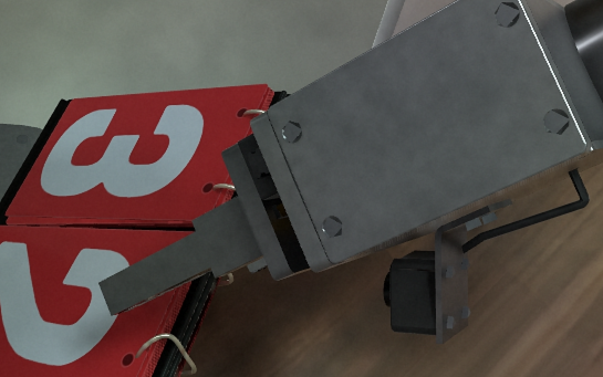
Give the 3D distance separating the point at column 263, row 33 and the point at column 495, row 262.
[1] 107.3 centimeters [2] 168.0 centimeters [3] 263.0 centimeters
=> 1
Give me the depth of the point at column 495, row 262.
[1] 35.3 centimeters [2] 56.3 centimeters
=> 2
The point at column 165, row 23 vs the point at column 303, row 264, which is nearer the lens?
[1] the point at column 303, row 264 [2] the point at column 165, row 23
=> 1
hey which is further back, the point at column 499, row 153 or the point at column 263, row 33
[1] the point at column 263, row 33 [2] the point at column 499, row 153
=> 1
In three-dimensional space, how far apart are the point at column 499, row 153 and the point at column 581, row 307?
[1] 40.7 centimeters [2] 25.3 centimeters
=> 1
